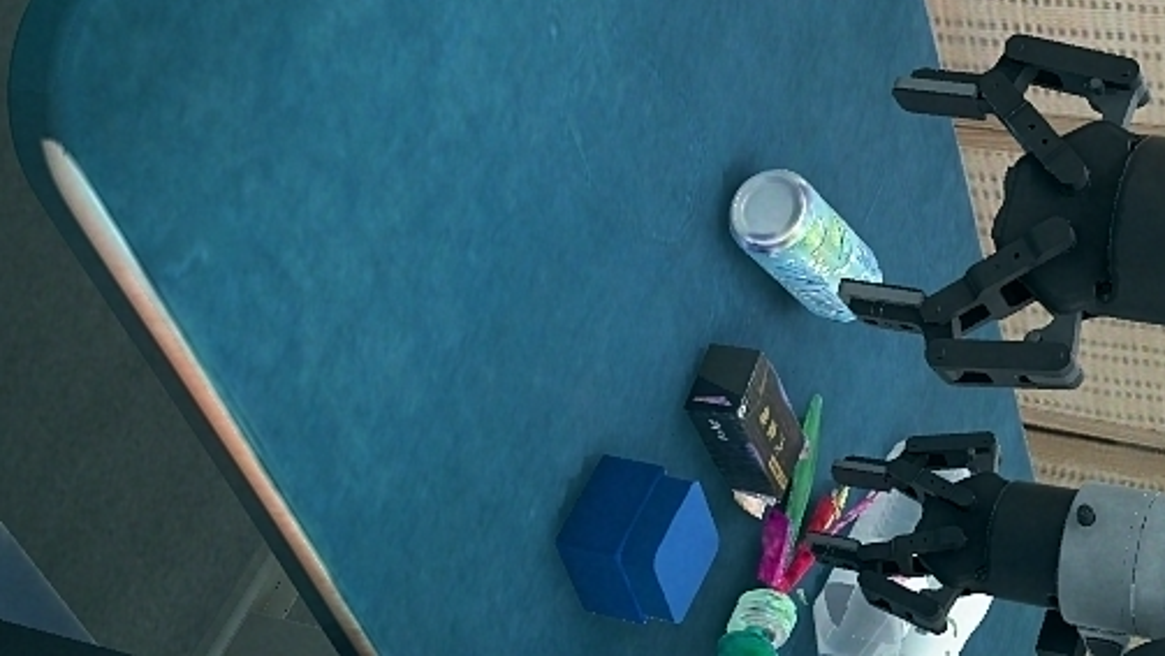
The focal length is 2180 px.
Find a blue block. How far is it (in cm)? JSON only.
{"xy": [638, 571], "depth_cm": 119.0}
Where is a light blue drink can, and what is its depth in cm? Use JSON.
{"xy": [788, 246], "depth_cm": 132.3}
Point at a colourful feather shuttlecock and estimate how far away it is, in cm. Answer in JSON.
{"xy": [749, 624], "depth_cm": 142.1}
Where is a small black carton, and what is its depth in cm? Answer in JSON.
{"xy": [763, 450], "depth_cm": 135.4}
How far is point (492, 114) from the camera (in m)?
1.09
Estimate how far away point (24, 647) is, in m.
1.13
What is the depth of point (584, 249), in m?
1.19
